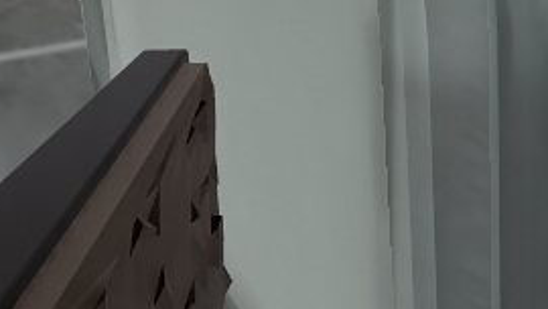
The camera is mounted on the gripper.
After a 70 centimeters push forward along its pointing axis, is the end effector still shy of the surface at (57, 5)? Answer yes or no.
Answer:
No
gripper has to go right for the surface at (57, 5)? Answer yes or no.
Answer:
No
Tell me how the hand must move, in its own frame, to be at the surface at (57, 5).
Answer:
Left 16.1 centimeters, down 6.9 centimeters, forward 34.7 centimeters
